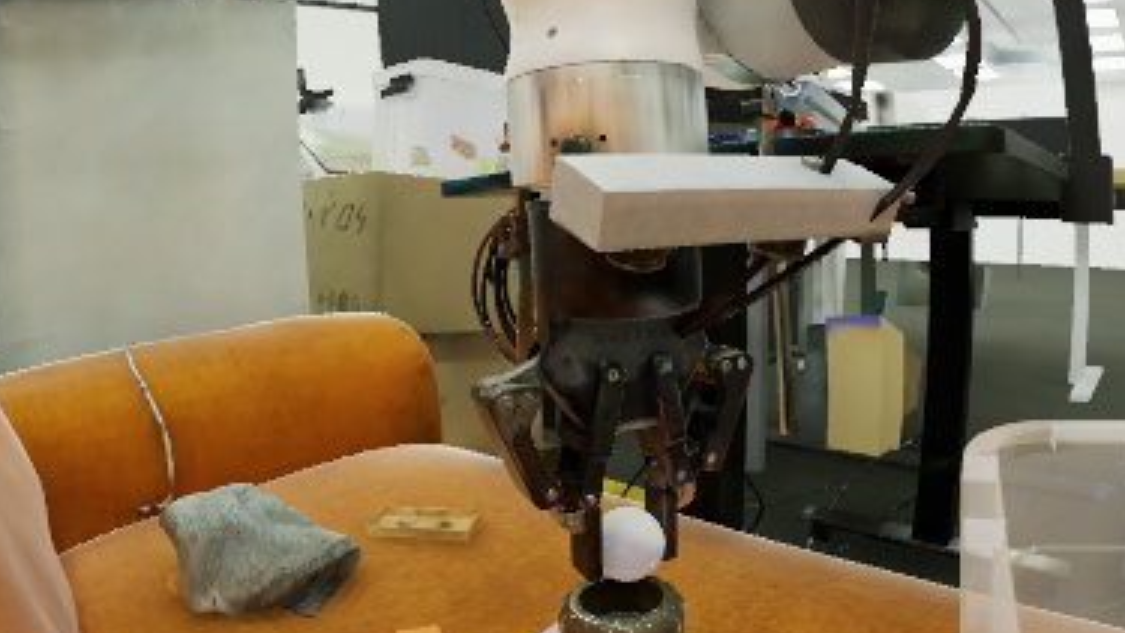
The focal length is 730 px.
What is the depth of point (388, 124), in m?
1.693
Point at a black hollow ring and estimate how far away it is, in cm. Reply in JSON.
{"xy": [616, 610], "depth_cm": 36.2}
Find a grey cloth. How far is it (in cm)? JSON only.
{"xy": [259, 553], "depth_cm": 45.3}
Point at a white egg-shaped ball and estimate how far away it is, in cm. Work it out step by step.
Pixel: (640, 547)
Endpoints: (634, 507), (634, 579)
Apparent span = 579 - 507 = 72 px
True span: about 3.4 cm
Depth = focal length * true span / apparent span = 730 * 3.4 / 72 = 34.5 cm
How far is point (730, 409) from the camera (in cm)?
33.8
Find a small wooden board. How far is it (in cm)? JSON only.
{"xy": [382, 523], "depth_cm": 59.6}
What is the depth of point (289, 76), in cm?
98.6
